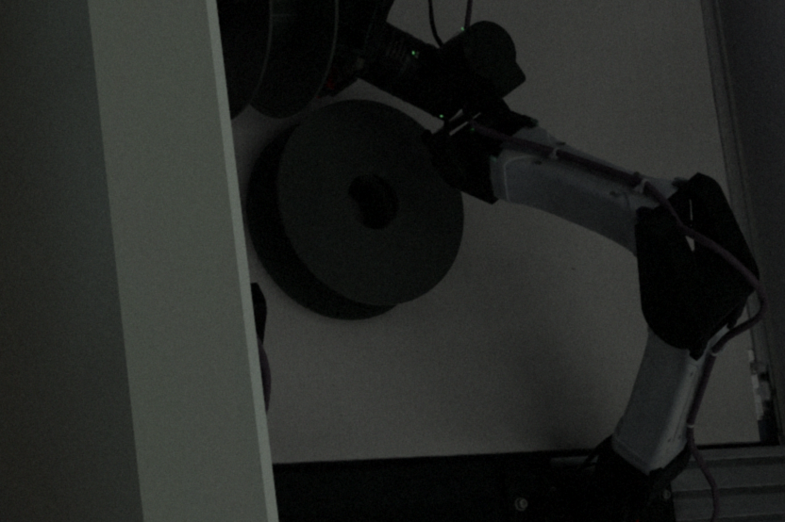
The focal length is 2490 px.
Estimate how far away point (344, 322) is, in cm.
236.9
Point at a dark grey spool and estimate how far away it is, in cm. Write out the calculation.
Pixel: (369, 267)
Endpoints: (301, 122), (404, 303)
Size in pixels = sqrt((404 - 301)^2 + (303 - 122)^2) = 208 px
True size: about 19.5 cm
Depth = focal length * true size / size in pixels = 2490 * 19.5 / 208 = 233.4 cm
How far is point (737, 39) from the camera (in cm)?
277.5
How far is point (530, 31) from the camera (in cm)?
258.4
